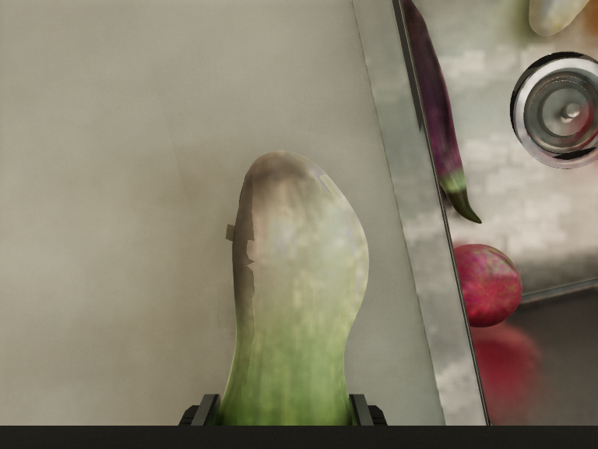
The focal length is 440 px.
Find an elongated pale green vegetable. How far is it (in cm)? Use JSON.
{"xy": [301, 367], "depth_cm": 17.3}
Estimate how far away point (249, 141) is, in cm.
24.5
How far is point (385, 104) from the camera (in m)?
0.240
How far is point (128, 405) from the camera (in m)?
0.260
